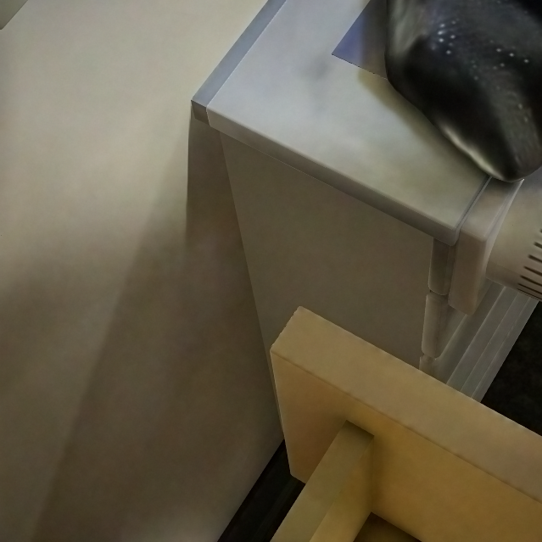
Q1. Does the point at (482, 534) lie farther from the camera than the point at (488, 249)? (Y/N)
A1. N

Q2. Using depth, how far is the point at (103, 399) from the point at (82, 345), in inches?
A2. approximately 2.4 in

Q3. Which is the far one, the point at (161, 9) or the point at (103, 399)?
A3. the point at (103, 399)

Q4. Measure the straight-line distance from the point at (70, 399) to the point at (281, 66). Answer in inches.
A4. approximately 7.2 in

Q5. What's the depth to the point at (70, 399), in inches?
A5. approximately 21.3 in

